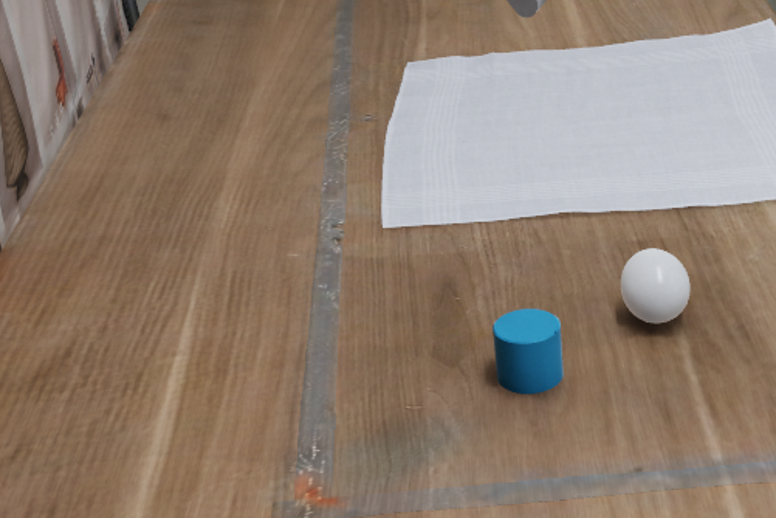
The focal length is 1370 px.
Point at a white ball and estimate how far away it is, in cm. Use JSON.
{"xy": [643, 279], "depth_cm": 91.0}
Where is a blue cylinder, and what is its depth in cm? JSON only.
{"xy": [518, 331], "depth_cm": 86.2}
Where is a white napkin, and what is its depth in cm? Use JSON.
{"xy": [516, 123], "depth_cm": 126.8}
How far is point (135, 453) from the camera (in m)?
0.842
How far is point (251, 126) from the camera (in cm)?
131.1
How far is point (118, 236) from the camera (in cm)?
111.6
